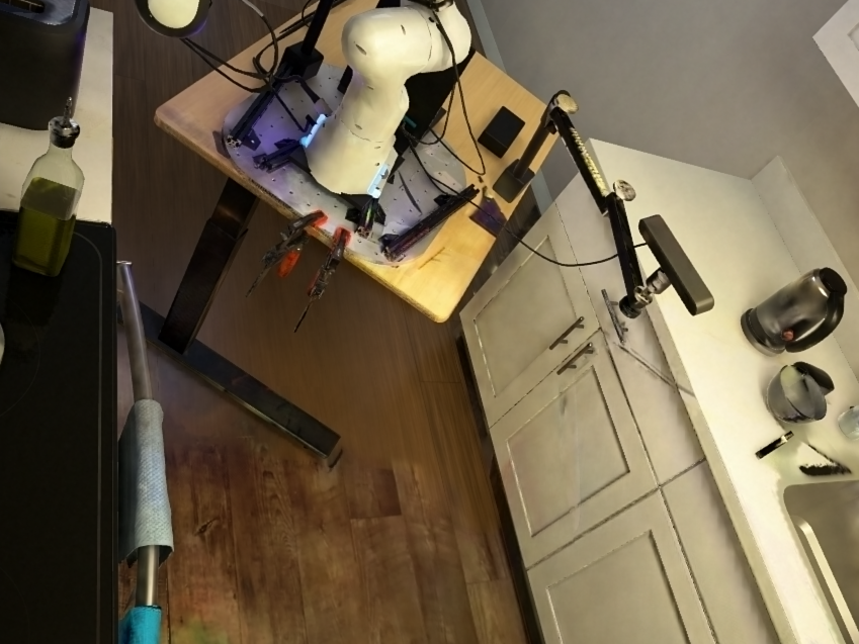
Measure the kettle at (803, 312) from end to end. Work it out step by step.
True size ~ 25.1 cm
Edge pixels: (752, 346), (846, 285)
Size in the image = sqrt((846 - 752)**2 + (346 - 285)**2) = 112 px
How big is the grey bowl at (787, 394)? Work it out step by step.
True size ~ 13.4 cm
Edge pixels: (774, 377), (817, 420)
Size in the image = sqrt((817 - 774)**2 + (420 - 377)**2) = 61 px
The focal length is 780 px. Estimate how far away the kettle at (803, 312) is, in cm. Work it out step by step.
Depth = focal length * true size / size in the image = 780 * 25.1 / 112 = 174.8 cm
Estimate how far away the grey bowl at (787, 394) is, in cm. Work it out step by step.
Depth = focal length * true size / size in the image = 780 * 13.4 / 61 = 171.3 cm
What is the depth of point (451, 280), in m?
1.606
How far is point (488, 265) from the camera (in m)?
2.930
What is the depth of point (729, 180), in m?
2.295
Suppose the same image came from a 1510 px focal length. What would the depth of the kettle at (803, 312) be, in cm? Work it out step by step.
Depth = focal length * true size / size in the image = 1510 * 25.1 / 112 = 338.4 cm
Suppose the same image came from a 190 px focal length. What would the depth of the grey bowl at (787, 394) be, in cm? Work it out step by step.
Depth = focal length * true size / size in the image = 190 * 13.4 / 61 = 41.7 cm
